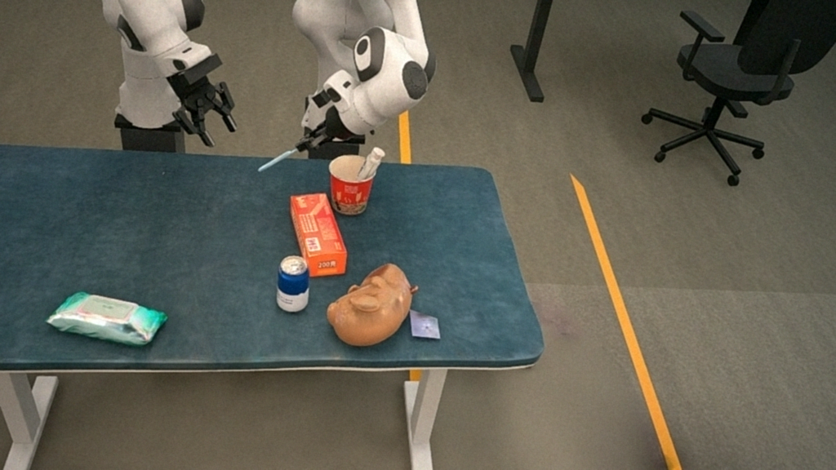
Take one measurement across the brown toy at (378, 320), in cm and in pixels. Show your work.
Actual span ≈ 16.7 cm
Edge pixels: (344, 341), (411, 301)
Apparent span = √((411 − 344)² + (341 − 301)²) = 78 px
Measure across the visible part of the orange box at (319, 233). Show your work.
Actual span ≈ 9.6 cm
Edge pixels: (298, 240), (337, 229)
Apparent span = √((337 − 298)² + (240 − 229)²) = 41 px
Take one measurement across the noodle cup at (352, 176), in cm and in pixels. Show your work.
Actual span ≈ 14.8 cm
Edge pixels: (352, 155), (352, 214)
Apparent span = 214 − 155 = 59 px
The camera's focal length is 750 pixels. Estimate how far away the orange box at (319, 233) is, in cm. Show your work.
Depth = focal length × actual span / apparent span = 750 × 9.6 / 41 = 175.6 cm
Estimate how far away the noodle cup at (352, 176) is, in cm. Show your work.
Depth = focal length × actual span / apparent span = 750 × 14.8 / 59 = 188.1 cm
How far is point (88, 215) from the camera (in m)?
1.718
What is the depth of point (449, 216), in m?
1.905
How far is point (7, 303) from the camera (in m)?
1.491
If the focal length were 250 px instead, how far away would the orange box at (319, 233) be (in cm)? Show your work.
Depth = focal length × actual span / apparent span = 250 × 9.6 / 41 = 58.5 cm
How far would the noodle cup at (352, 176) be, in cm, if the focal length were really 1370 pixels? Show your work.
Depth = focal length × actual span / apparent span = 1370 × 14.8 / 59 = 343.7 cm
